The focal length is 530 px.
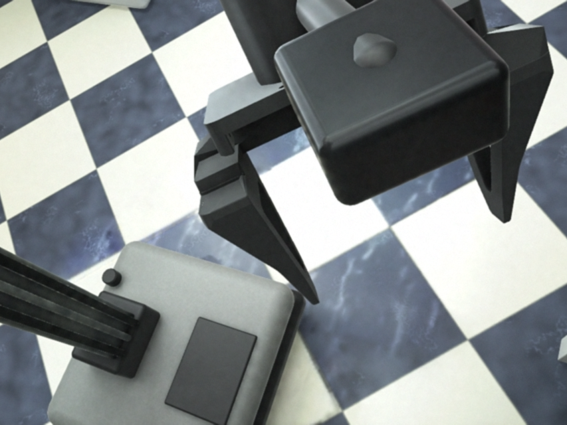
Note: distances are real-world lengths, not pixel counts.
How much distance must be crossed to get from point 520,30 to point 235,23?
0.321 ft

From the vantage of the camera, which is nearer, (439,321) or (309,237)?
(439,321)

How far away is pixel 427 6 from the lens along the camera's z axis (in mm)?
121

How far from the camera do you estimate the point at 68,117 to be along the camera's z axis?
1.821m

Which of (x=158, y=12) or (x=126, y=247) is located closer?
(x=126, y=247)

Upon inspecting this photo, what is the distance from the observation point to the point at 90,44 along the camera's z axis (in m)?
1.948

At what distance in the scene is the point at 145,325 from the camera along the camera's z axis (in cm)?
117.1

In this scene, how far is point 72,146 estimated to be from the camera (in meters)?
1.761

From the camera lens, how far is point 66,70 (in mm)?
1919

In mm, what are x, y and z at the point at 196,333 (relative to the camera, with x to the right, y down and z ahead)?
(-196, 272, 1184)

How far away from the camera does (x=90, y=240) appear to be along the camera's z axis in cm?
159.0

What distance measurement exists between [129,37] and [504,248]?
145.6 cm

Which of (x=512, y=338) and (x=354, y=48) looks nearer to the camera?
(x=354, y=48)

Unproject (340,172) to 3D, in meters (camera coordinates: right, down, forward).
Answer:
(0.012, -0.008, 0.112)

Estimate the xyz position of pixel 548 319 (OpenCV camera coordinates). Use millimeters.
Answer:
(606, 246, 1225)

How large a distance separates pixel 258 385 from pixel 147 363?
10.24 inches

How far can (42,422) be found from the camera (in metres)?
1.387

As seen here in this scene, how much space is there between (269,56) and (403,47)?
0.079 metres

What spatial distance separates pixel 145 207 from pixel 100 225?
15.5 cm

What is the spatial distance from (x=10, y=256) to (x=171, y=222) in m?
0.766

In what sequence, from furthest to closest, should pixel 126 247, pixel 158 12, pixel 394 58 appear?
1. pixel 158 12
2. pixel 126 247
3. pixel 394 58

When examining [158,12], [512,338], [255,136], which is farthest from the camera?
[158,12]

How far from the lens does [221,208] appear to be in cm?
19.1
